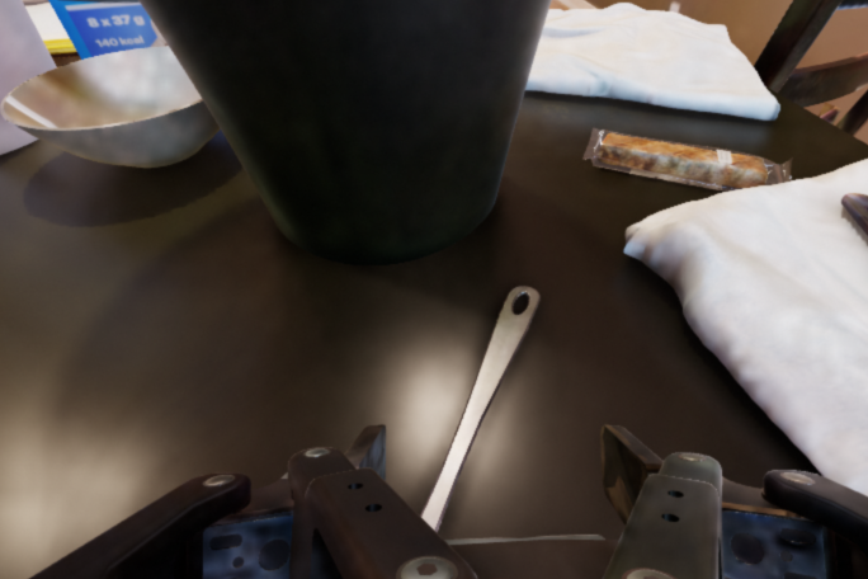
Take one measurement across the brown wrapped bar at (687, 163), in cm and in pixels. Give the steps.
Physical size ≈ 15.6 cm
Endpoints: (586, 148), (791, 179)
Size in pixels = √((791 - 586)² + (179 - 148)²) = 207 px
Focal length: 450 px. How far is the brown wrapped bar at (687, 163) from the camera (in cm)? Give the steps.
Distance = focal length × physical size / size in pixels = 450 × 15.6 / 207 = 33.9 cm
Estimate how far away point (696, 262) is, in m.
0.241
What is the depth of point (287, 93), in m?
0.196
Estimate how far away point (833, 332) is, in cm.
20.7
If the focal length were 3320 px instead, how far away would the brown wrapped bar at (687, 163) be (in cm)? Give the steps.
Distance = focal length × physical size / size in pixels = 3320 × 15.6 / 207 = 250.2 cm
